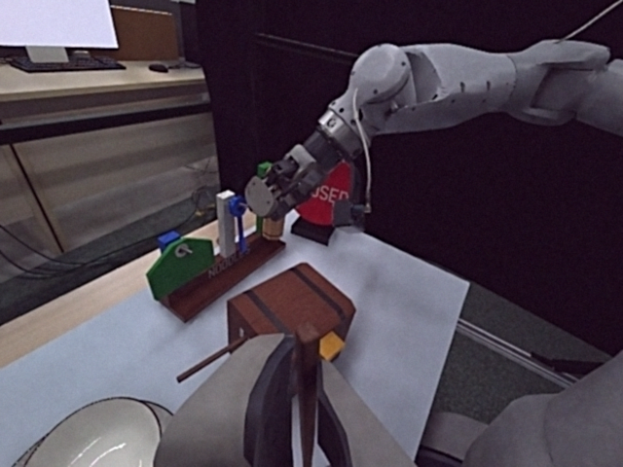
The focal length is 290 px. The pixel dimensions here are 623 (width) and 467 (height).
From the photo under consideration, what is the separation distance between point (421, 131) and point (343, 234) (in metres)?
0.932

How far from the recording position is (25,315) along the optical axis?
1.534 ft

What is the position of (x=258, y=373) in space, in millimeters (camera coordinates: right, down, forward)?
(-12, 31, 64)

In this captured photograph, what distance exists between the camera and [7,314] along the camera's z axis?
3.620 feet

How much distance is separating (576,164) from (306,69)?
51.56 inches

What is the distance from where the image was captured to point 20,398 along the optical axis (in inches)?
14.10

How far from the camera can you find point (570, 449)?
28.4 cm

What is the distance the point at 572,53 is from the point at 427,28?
0.958 m

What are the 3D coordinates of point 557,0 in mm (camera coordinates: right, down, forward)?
(875, -830, 1020)

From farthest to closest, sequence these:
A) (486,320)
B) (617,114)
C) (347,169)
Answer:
(486,320) → (347,169) → (617,114)

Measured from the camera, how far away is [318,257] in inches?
25.89

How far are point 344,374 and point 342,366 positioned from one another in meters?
0.013

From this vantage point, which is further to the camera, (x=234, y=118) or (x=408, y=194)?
(x=408, y=194)

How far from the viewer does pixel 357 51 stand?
4.457 ft

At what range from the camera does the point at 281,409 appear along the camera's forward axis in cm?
7.8

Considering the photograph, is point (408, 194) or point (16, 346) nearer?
point (16, 346)

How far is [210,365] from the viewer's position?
42.6 centimetres
